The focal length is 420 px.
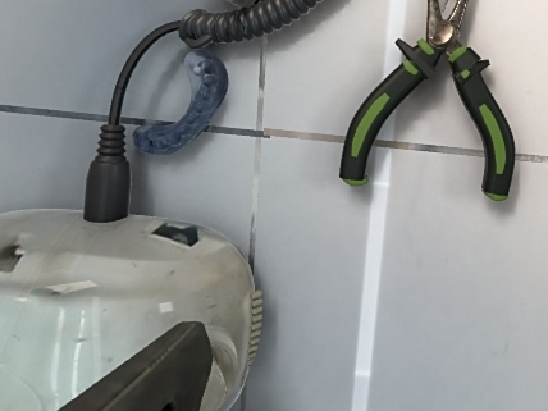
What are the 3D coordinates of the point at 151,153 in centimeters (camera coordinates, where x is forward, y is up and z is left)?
(23.2, 2.9, 5.2)

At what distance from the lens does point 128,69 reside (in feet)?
0.69

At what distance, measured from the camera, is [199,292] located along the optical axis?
208 mm

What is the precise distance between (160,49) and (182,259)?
0.10 m

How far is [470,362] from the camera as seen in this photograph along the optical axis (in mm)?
216

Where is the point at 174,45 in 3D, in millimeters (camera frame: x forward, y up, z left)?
(221, 81, 44)

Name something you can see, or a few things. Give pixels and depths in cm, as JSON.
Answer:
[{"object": "black cable plug", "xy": [108, 192], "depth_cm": 22.3}, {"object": "dark blue dental model", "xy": [215, 78], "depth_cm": 20.8}]

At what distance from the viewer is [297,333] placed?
24.2 centimetres

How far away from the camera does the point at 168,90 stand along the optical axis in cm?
22.8

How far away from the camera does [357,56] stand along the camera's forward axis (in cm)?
19.3

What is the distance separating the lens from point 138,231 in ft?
0.72

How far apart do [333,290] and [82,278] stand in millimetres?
106

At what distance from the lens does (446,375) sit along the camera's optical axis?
22.2cm

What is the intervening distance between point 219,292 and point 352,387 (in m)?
0.09
